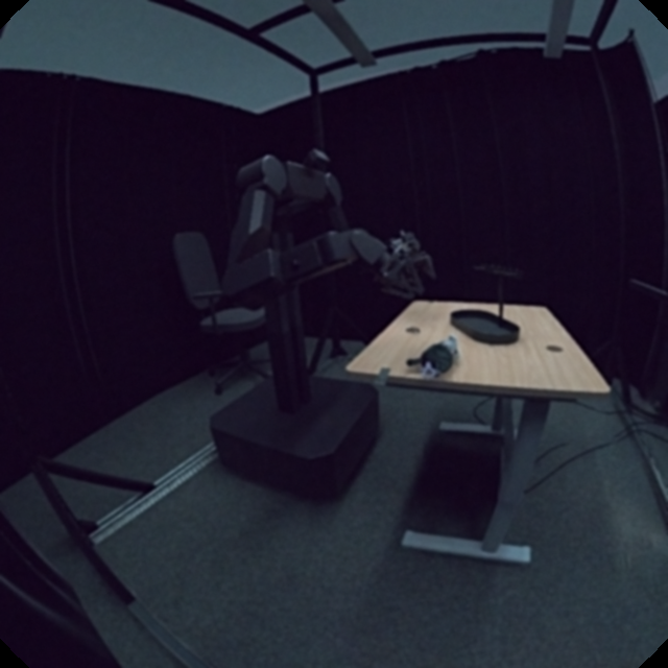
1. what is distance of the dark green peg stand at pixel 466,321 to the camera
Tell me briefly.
97.8 cm from the camera.
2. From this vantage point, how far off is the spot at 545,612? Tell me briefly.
About 47.2 cm from the camera.
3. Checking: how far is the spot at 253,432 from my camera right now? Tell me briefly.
About 114.0 cm from the camera.
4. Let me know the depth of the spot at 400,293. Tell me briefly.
It's 73.8 cm away.
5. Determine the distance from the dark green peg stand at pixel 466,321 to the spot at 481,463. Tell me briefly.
The distance is about 65.7 cm.
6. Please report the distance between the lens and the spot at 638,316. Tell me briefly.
I'd say 135.3 cm.
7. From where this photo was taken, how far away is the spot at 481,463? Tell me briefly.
Roughly 115.9 cm from the viewpoint.
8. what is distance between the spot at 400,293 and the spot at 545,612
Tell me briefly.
~101.2 cm
